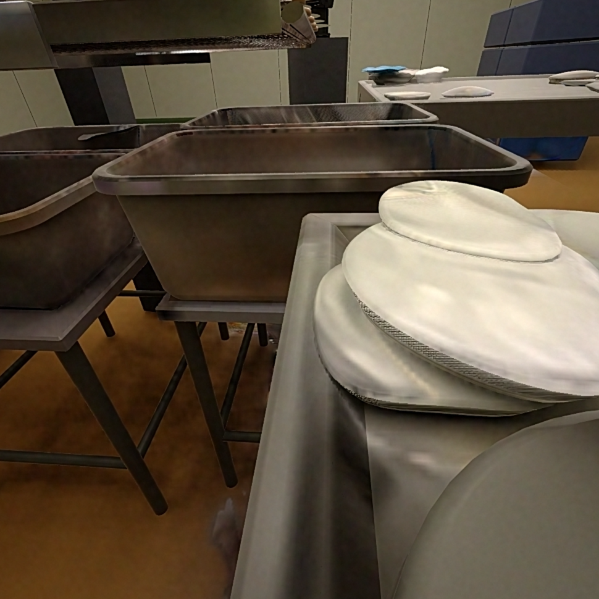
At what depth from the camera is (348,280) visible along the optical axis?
0.635ft

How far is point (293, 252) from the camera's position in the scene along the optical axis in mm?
475

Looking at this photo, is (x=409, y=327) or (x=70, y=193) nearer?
(x=409, y=327)

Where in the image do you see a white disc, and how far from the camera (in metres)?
(458,204), 0.255 metres

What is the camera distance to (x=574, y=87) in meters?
1.29

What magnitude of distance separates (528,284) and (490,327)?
47 mm

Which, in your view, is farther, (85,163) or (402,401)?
(85,163)

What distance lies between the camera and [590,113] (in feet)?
3.14

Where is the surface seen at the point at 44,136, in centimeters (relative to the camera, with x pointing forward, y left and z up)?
(106.1, 80.2, 51.3)

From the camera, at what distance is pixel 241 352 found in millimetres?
1024

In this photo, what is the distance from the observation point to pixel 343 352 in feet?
0.57

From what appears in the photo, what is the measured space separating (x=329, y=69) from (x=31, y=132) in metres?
0.93

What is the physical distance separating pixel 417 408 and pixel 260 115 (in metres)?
1.03

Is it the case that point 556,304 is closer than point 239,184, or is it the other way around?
point 556,304

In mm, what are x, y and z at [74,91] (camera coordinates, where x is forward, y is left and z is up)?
(1081, 720, 664)

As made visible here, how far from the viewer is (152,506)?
84.3 centimetres

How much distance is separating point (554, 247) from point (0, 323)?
71.0cm

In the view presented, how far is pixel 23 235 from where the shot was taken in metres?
0.46
